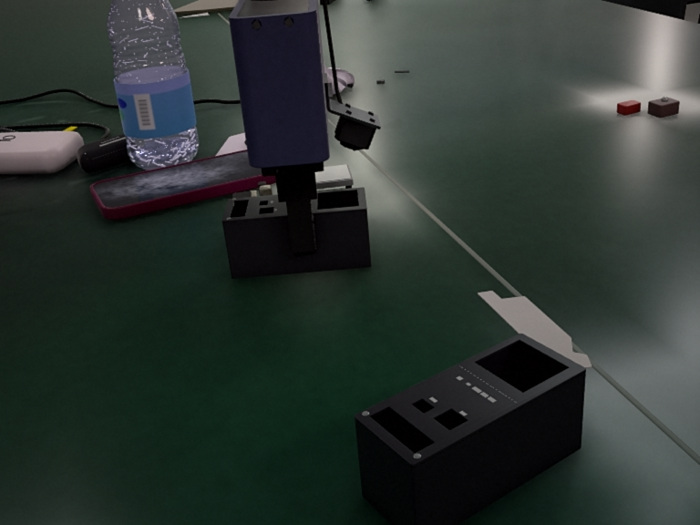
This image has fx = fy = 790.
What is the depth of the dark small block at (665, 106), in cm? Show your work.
Actual size ≈ 3.0 cm
Edge pixels: (648, 110), (679, 103)
Size in pixels = √((679 - 648)² + (110 - 103)²) = 32 px
Distance = focal length · actual size / size in pixels = 790 · 3.0 / 32 = 74.1 cm
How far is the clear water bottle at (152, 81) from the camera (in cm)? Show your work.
Actual size ≈ 6.9 cm
Edge pixels: (114, 87), (189, 76)
Size in pixels = √((189 - 114)² + (87 - 76)²) = 76 px
Distance = focal length · actual size / size in pixels = 790 · 6.9 / 76 = 71.7 cm
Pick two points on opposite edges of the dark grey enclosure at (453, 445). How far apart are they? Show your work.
Actual size ≈ 10.7 cm
Edge pixels: (361, 491), (585, 381)
Size in pixels = √((585 - 361)² + (491 - 381)²) = 250 px
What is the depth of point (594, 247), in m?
0.538
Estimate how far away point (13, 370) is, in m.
0.459
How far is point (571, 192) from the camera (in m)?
0.626
